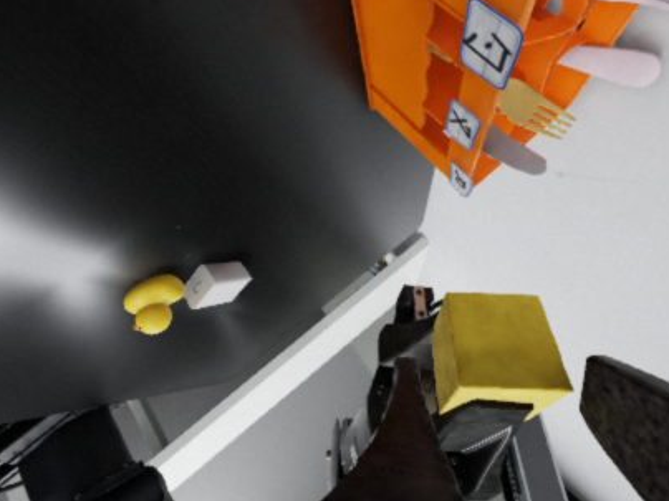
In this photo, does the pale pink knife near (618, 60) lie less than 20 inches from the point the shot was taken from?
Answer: yes
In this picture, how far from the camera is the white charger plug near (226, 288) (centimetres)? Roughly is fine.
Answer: 38 centimetres
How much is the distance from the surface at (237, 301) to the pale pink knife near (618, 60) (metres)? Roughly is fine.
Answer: 0.48 metres
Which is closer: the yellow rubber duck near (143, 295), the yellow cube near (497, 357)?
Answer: the yellow cube
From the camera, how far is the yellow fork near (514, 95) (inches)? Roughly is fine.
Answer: 9 inches
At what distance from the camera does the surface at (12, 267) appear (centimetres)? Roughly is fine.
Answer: 24 centimetres
